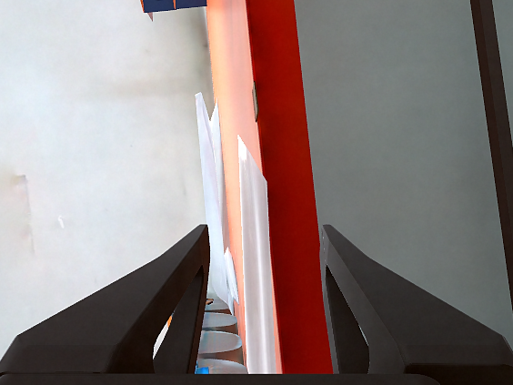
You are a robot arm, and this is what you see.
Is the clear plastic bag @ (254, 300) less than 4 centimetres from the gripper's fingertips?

nope

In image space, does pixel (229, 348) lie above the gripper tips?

nope

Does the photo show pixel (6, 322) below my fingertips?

yep

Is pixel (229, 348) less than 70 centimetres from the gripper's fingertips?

yep

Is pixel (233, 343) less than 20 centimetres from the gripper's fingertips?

nope

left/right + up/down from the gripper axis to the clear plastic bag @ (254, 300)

left by 0.6 centimetres, then down by 6.5 centimetres

